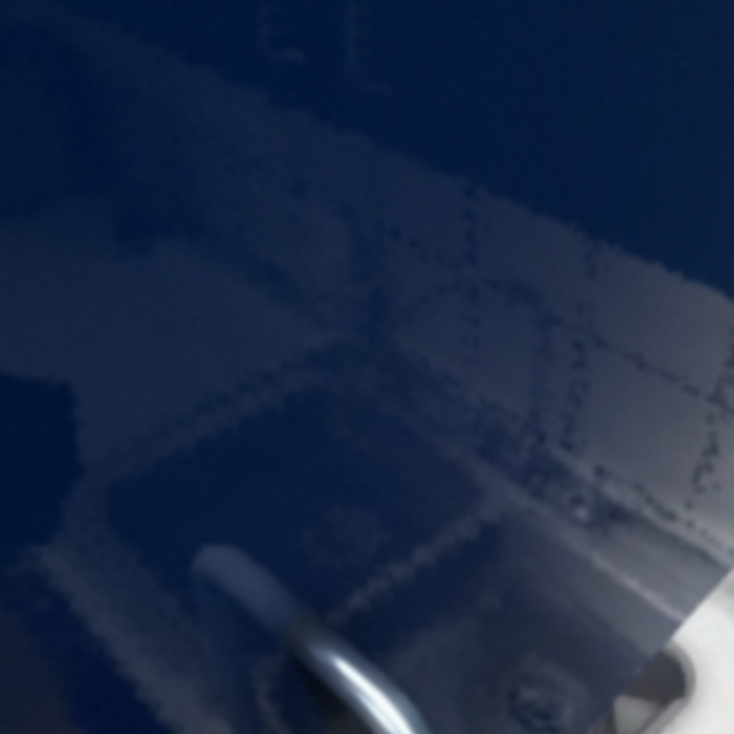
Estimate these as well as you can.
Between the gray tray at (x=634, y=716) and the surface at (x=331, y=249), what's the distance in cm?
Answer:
92.5 cm
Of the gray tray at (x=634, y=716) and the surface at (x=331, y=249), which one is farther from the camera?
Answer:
the gray tray at (x=634, y=716)
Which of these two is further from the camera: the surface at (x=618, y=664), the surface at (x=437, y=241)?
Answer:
the surface at (x=618, y=664)
